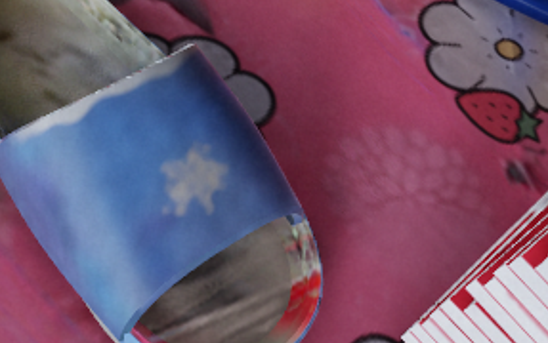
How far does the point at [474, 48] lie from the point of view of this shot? 384 mm
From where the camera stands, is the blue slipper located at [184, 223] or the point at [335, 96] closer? the blue slipper located at [184, 223]
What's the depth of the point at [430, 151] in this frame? 351 mm
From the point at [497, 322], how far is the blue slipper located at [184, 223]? 94 mm
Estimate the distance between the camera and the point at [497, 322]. 209 mm
